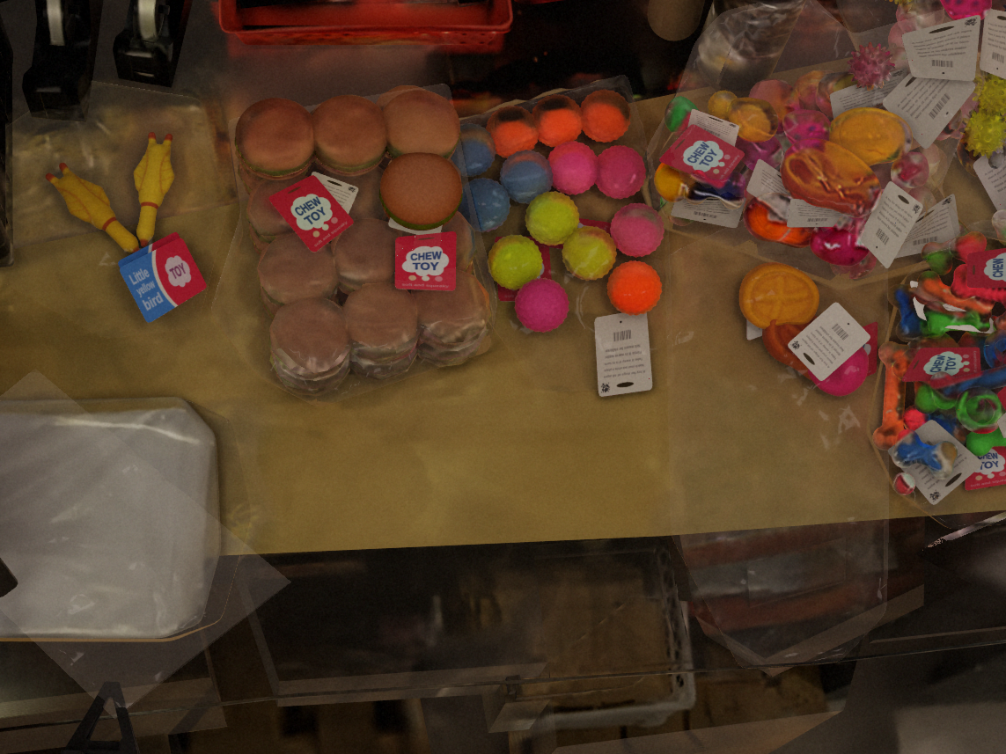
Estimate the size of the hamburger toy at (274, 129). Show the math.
True size: about 8.9 cm
Opposite edges: (274, 97), (274, 179)
Size in the image = 179 - 97 = 82 px
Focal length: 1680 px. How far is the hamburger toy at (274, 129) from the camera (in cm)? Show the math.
Distance from the camera = focal length * true size / size in the image = 1680 * 8.9 / 82 = 182.3 cm
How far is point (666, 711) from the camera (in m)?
1.990
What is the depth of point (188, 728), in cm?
239.2
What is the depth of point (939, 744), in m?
2.577
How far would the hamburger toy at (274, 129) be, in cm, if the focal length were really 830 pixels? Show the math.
Distance from the camera = focal length * true size / size in the image = 830 * 8.9 / 82 = 90.1 cm
